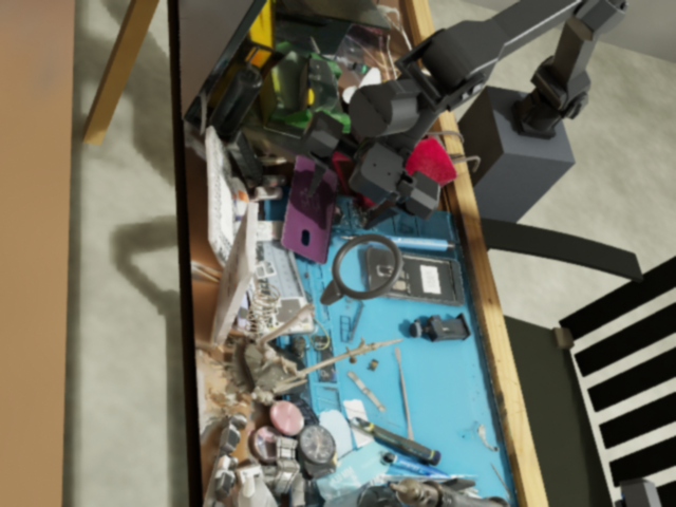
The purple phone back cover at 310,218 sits 46.8 inches from the camera.
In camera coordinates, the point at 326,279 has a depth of 46.3 inches.
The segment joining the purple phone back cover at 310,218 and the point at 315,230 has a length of 0.7 inches.
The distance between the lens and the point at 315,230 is 46.7 inches.
